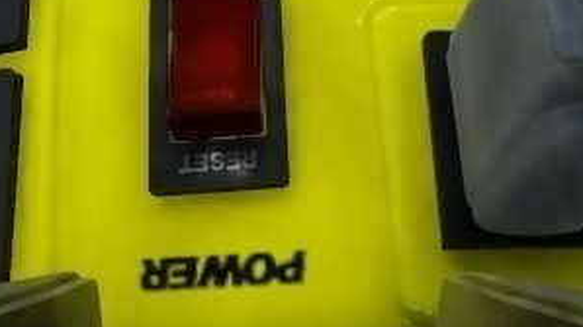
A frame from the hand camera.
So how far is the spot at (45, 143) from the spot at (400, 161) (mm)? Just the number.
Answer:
40
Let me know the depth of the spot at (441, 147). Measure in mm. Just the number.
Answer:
137
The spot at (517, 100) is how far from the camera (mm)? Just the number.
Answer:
116
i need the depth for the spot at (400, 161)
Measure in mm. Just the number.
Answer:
138
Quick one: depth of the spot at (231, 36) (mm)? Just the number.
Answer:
147
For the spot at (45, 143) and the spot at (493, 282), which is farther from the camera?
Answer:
spot at (45, 143)
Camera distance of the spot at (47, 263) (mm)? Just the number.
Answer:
137
